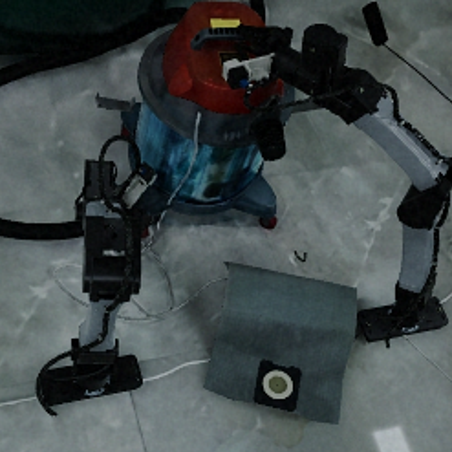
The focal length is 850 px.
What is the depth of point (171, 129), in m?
1.663
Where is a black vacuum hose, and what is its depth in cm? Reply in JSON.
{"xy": [11, 227], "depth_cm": 182.2}
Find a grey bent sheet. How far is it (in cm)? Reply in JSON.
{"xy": [257, 357], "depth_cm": 176.5}
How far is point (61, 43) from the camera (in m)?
2.065
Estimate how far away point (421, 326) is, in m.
1.849
